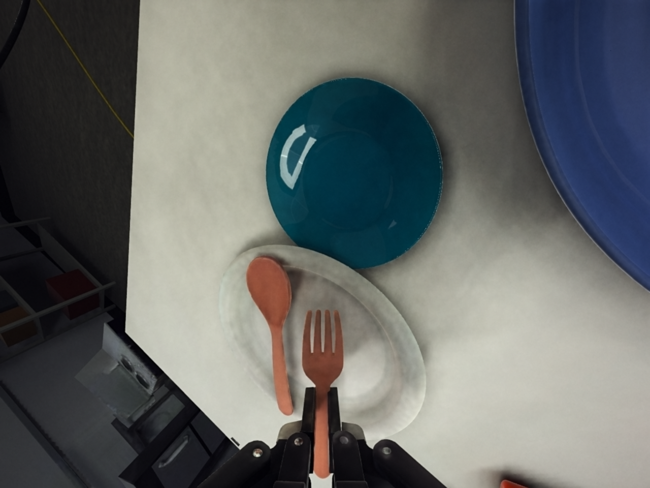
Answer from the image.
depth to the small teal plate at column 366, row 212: 131 millimetres
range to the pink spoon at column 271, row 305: 168 millimetres
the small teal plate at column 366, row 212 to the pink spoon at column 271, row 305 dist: 97 millimetres
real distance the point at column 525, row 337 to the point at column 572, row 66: 121 millimetres
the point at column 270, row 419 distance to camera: 273 millimetres
